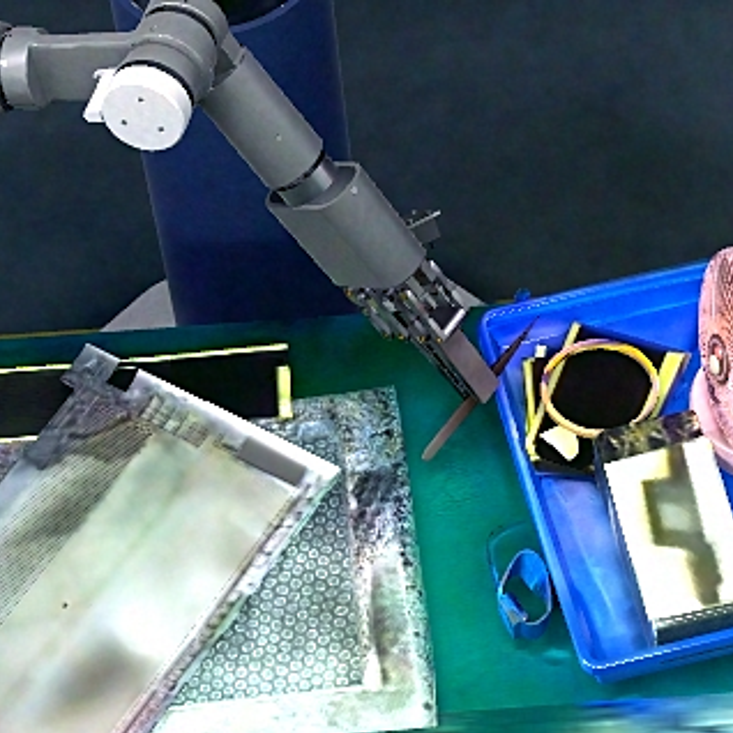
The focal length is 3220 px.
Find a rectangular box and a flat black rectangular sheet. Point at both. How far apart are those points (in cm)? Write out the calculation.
Rectangular box: pixel (671, 489), depth ≈ 222.6 cm
Flat black rectangular sheet: pixel (35, 388), depth ≈ 239.1 cm
Difference in the image plane ≈ 46.4 cm
Depth difference = 239.1 − 222.6 = 16.5 cm
Distance = √(difference in the image plane² + depth difference²) = √(46.4² + 16.5²) = 49.2 cm
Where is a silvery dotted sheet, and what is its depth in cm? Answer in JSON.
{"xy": [335, 591], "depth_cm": 228.3}
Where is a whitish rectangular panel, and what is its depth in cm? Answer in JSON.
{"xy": [88, 508], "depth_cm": 232.8}
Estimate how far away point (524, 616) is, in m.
2.238
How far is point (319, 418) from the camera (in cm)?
236.1
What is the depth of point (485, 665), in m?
2.246
